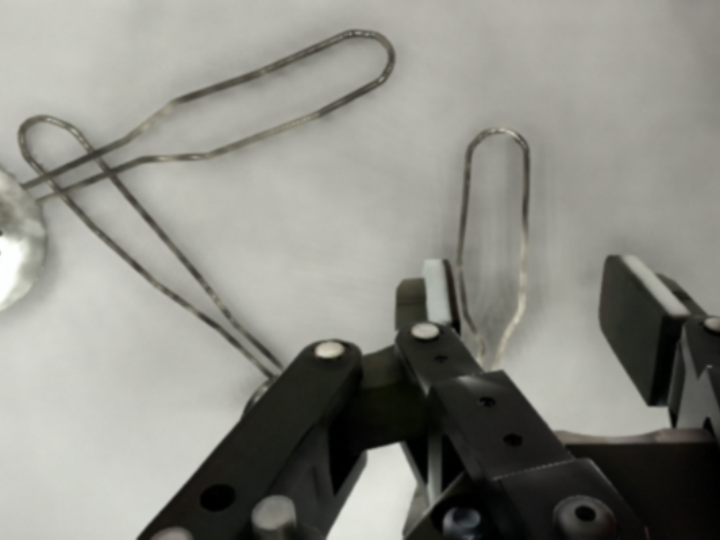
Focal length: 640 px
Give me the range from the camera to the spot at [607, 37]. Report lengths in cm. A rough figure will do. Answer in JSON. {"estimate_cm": 15}
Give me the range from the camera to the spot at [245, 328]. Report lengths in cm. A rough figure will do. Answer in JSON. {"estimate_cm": 21}
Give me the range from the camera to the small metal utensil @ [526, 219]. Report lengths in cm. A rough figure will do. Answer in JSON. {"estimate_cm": 18}
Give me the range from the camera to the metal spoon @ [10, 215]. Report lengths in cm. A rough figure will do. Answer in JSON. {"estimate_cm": 18}
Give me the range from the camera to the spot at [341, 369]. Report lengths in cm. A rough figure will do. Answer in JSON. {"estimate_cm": 11}
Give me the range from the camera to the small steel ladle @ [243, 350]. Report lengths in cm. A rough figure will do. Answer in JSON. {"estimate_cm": 21}
